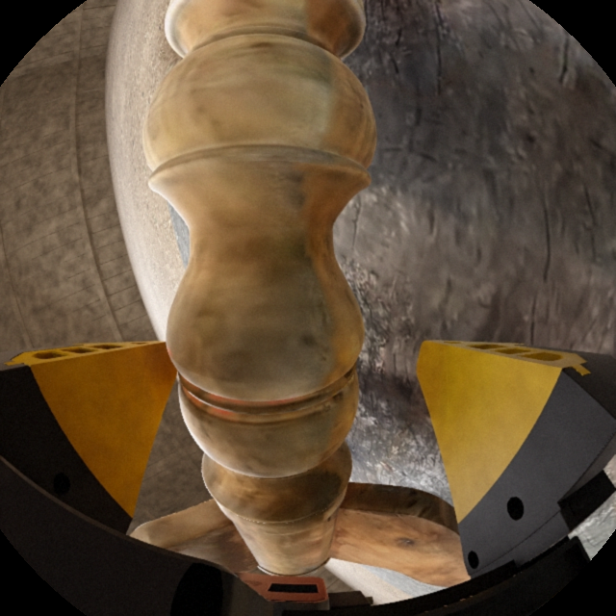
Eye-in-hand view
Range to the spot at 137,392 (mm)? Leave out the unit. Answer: 67
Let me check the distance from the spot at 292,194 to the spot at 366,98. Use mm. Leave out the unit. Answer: 38
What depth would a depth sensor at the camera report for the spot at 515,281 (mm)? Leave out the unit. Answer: 97
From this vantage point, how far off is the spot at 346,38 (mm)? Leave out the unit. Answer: 62
